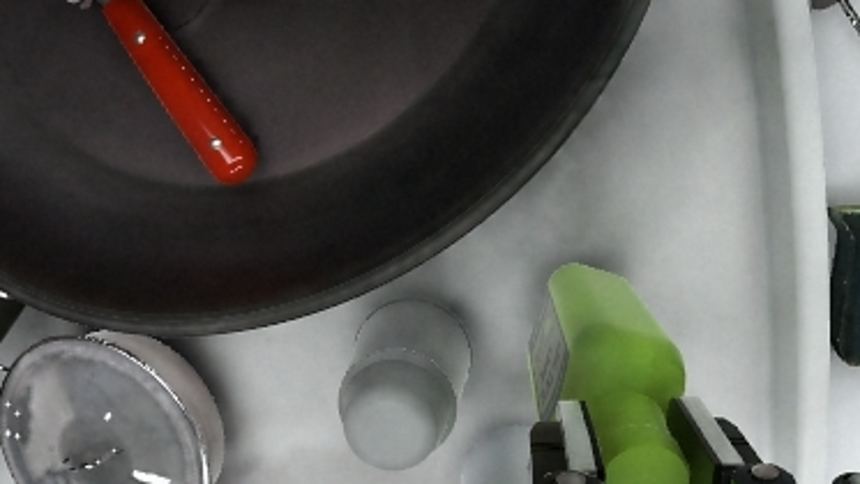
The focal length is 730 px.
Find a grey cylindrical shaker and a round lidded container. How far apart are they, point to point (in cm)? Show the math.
Grey cylindrical shaker: at (400, 395), depth ≈ 20.9 cm
Round lidded container: at (93, 473), depth ≈ 25.4 cm
Difference in the image plane ≈ 13.8 cm
Depth difference = 25.4 − 20.9 = 4.5 cm
Straight-line distance = √(difference in the image plane² + depth difference²) = √(13.8² + 4.5²) = 14.5 cm
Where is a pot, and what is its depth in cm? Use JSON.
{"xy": [190, 390], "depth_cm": 26.5}
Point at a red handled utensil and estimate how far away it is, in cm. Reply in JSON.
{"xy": [171, 65], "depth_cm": 22.9}
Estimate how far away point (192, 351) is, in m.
0.279
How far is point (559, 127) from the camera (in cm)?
19.9
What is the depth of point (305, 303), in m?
0.214
